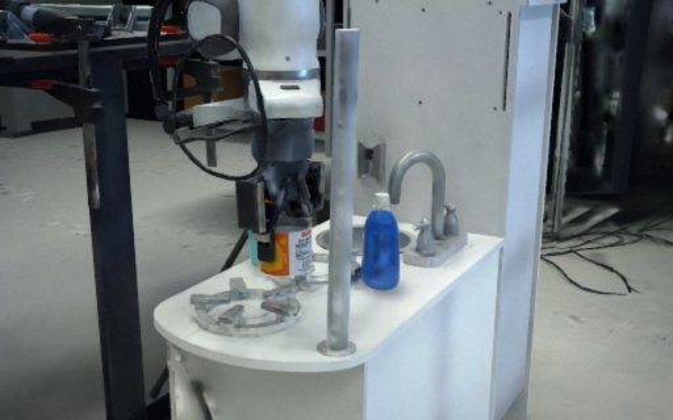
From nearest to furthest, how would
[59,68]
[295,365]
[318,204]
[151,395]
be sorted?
[295,365]
[318,204]
[59,68]
[151,395]

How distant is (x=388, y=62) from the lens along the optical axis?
1387 mm

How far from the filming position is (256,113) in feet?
3.10

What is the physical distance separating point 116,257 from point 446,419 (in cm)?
57.6

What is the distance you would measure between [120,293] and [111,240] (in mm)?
94

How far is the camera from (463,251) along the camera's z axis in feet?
4.24

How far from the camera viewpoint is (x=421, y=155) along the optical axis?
1.22 metres

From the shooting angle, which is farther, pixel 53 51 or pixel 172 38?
pixel 172 38

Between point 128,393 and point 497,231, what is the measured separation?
0.68m

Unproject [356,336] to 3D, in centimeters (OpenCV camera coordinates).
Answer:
(2.4, 14.9, 97.7)

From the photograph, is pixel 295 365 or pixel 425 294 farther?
pixel 425 294

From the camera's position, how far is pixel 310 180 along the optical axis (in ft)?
3.41

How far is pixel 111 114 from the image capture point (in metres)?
1.28

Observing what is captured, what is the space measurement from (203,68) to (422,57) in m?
0.35

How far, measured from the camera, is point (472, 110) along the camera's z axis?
1337mm

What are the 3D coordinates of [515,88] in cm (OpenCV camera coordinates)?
(29.1, -19.7, 134.6)

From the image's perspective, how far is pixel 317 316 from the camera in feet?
3.39
